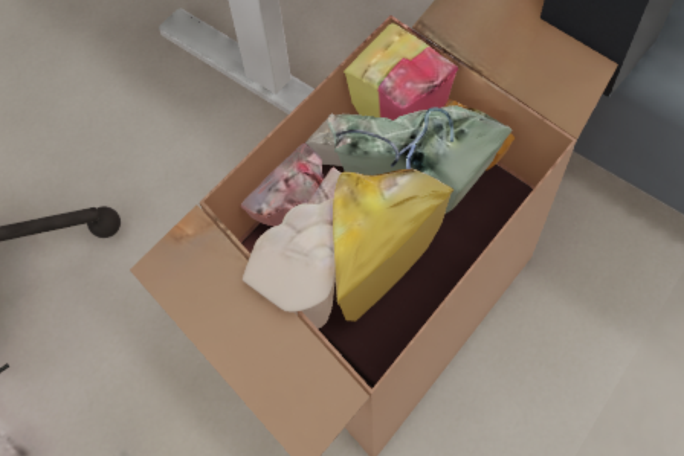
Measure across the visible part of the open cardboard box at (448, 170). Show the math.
Real span ≈ 67.7 cm
Opposite edges: (229, 385), (581, 42)
Span in pixels = √((581 - 229)² + (385 - 42)²) = 491 px
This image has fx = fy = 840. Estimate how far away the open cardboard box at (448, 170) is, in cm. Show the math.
Depth = focal length × real span / span in pixels = 840 × 67.7 / 491 = 115.8 cm
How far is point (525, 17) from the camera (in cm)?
123.0
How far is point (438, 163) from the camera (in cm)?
116.1
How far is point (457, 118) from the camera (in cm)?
120.4
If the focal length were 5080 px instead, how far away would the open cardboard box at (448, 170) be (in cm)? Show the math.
Depth = focal length × real span / span in pixels = 5080 × 67.7 / 491 = 700.4 cm
